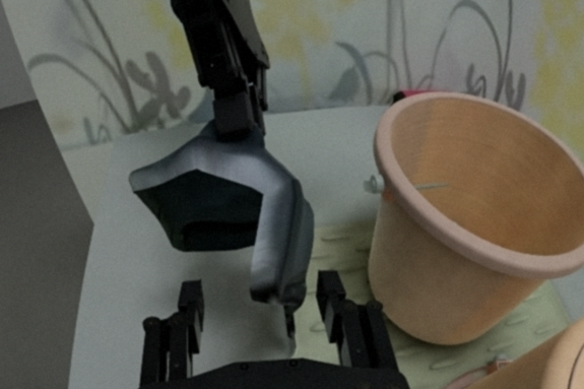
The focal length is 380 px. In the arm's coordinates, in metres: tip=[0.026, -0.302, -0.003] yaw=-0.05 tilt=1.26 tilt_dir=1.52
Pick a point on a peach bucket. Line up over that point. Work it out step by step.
Peach bucket: at (434, 184)
Going straight down, the gripper lands at: (260, 302)
Gap right in the image ≈ 0.190 m
Gap up in the image ≈ 0.163 m
Image right, in the arm's axes = (cos(yaw), sin(yaw)) = (cos(-0.05), sin(-0.05)) = (0.999, -0.050)
Image up, in the arm's axes = (-sin(yaw), cos(yaw)) = (0.050, 0.999)
Move = gap right · image right + gap up · image up = 0.190 · (0.999, -0.050) + 0.163 · (0.050, 0.999) = (0.198, 0.153) m
Target = tip + move = (0.026, -0.302) + (0.198, 0.153) = (0.224, -0.149) m
Length of the move = √(0.198² + 0.153²) = 0.250 m
Already lined up (within 0.02 m)? 0.250 ≥ 0.02, so no
